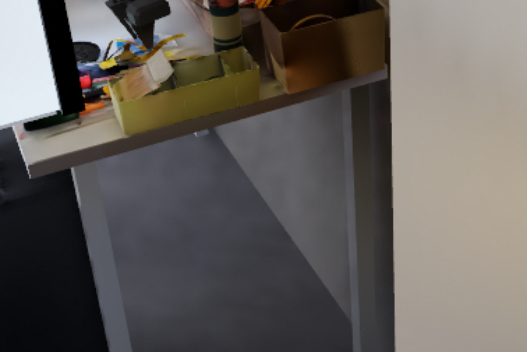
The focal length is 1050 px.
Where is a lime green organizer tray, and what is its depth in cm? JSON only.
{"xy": [186, 80], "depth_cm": 170.3}
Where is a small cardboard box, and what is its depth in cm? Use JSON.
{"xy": [339, 53], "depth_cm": 168.4}
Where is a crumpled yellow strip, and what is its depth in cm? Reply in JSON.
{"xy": [127, 45], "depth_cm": 178.8}
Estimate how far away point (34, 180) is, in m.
1.721
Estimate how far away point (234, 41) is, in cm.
170.8
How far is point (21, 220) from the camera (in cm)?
170.8
